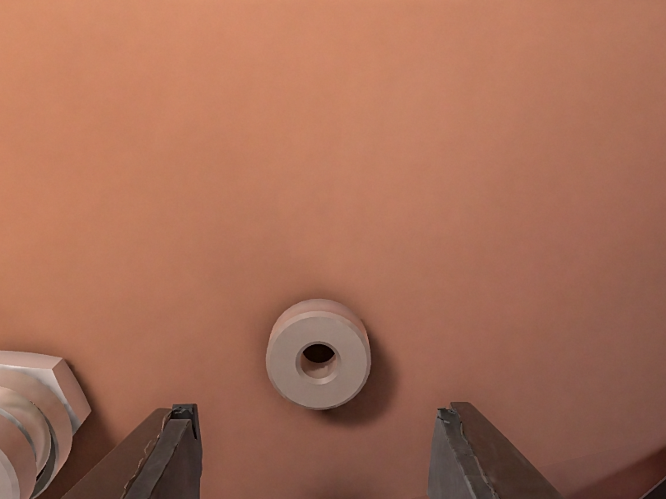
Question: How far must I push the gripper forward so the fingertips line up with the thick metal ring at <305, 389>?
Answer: 21 mm.

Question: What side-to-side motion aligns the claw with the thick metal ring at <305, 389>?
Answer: Left 2 mm.

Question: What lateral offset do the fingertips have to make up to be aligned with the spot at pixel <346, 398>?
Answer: Right 5 mm.

